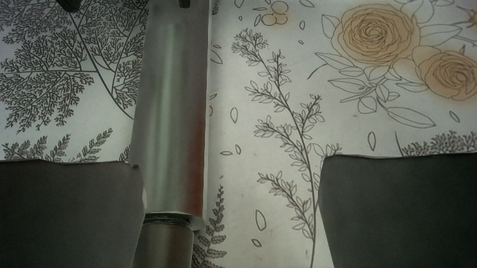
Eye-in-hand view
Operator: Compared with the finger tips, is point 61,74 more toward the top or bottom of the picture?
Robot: top
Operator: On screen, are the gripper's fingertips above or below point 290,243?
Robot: above
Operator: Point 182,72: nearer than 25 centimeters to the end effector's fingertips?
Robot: yes
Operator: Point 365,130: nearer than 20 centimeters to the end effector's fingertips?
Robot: yes
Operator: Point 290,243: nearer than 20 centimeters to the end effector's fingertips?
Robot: yes
